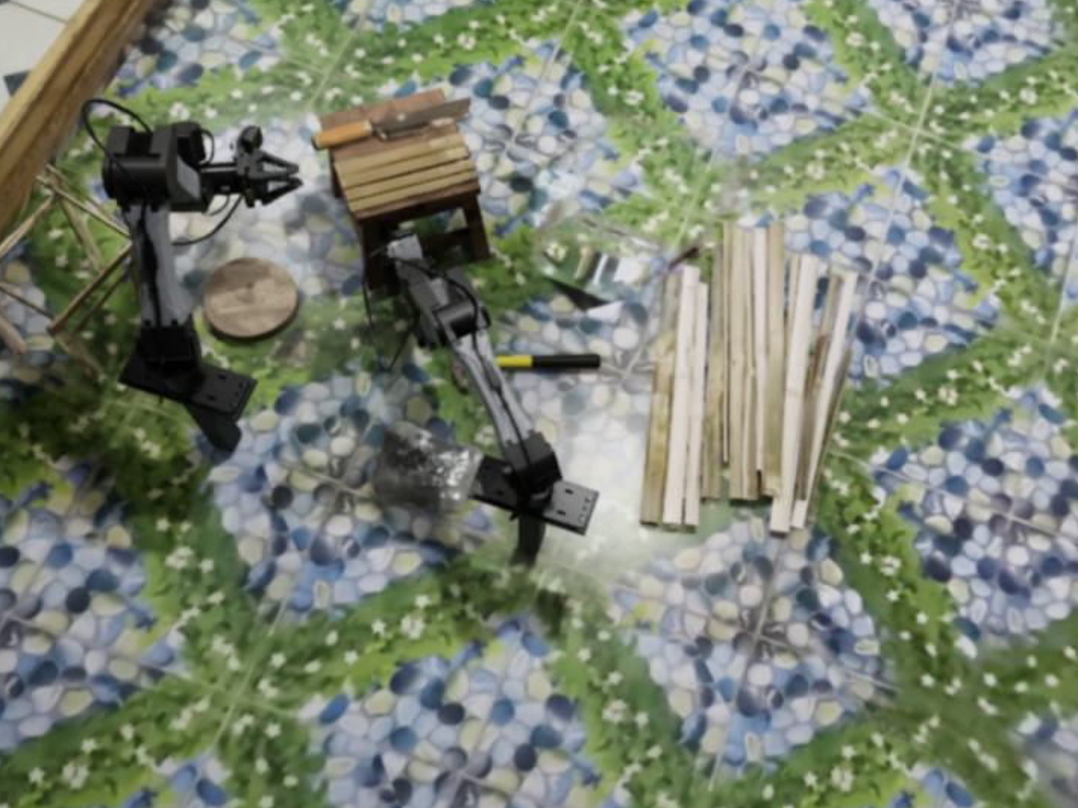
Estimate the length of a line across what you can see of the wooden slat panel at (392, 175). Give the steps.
True size ≈ 25.0 cm
Edges: (342, 188), (471, 156)
Size in pixels = √((471 - 342)² + (188 - 156)²) = 133 px
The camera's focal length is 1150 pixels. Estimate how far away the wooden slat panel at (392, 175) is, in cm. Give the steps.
Distance from the camera = focal length × true size / size in pixels = 1150 × 25.0 / 133 = 216.2 cm
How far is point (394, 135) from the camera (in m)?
2.216
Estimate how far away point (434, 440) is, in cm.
228.8
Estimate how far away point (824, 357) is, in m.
2.479
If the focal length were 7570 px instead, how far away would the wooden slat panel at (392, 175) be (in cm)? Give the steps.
Distance from the camera = focal length × true size / size in pixels = 7570 × 25.0 / 133 = 1422.9 cm
